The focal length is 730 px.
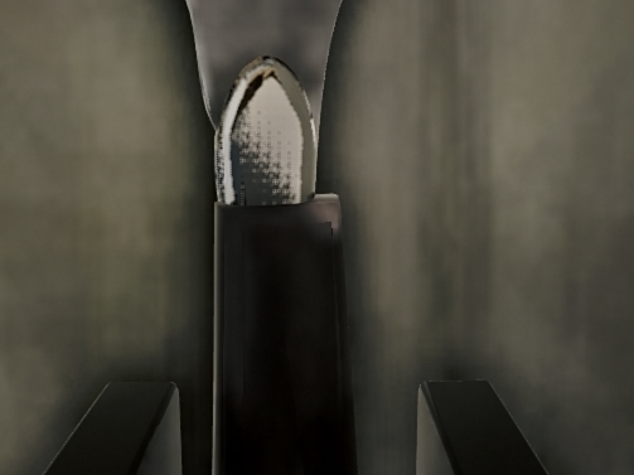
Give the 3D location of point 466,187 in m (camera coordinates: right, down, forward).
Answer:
(0.017, -0.006, 0.083)

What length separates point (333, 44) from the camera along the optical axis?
3.19 inches

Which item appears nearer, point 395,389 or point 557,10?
point 557,10

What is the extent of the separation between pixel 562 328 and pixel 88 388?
0.05m

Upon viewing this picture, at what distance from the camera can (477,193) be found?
82 mm

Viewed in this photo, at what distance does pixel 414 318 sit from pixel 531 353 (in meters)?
0.02

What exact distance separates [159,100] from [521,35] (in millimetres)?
38

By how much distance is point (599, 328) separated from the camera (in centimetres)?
6.5

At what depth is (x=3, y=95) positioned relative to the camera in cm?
7.4

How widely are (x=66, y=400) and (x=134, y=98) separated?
3.3 centimetres

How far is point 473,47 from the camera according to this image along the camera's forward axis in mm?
80

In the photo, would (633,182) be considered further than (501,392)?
No

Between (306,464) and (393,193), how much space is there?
1.25 inches

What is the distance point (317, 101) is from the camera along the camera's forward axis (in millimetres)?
74

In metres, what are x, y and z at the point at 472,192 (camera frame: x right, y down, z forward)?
(0.017, -0.005, 0.083)

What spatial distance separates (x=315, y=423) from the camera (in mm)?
71

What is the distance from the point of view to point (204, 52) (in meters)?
0.07

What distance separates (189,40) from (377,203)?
0.03 metres

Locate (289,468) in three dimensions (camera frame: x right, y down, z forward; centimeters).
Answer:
(-0.3, 2.2, 7.0)

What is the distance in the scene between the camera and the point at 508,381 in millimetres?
80
